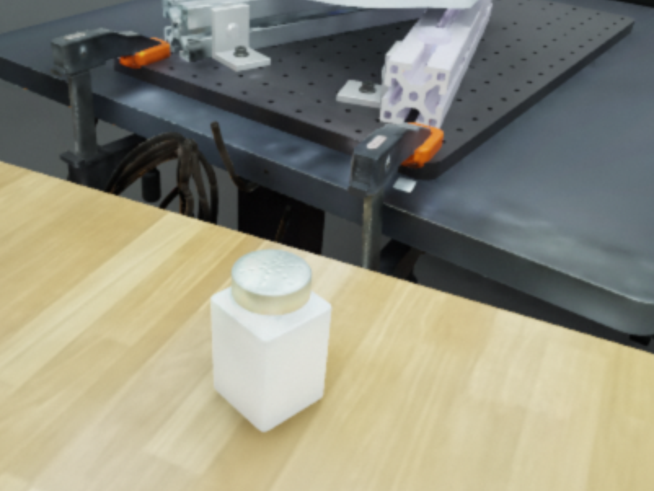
The maximum extent of the white bottle is roughly seven centimetres.
The span of the white bottle from edge to edge is five centimetres.
